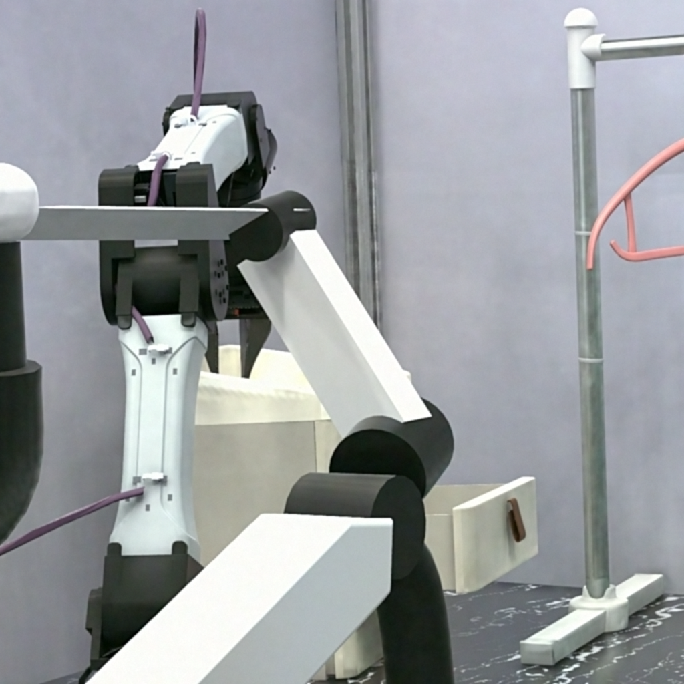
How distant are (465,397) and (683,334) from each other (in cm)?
27.2

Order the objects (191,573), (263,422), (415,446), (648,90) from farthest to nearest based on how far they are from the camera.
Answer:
(648,90), (263,422), (191,573), (415,446)

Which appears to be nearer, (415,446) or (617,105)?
(415,446)

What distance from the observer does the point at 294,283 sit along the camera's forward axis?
92.3 centimetres

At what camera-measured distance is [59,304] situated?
214.7 centimetres

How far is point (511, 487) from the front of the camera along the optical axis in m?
2.137

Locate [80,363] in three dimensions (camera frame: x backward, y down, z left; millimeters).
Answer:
(-2172, 20, 248)

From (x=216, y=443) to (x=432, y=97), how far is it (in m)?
0.613

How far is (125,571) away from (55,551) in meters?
0.403

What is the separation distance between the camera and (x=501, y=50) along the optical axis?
2.449m

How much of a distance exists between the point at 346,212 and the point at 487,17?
0.266 meters

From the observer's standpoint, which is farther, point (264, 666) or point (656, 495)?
point (656, 495)

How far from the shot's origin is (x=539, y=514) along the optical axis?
2.472 meters

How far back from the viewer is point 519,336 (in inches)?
97.13

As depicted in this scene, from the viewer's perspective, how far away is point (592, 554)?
2.205 m

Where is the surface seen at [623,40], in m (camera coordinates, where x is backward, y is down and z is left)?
(-2.149, -0.283, -0.264)

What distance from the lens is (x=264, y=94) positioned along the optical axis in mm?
2413
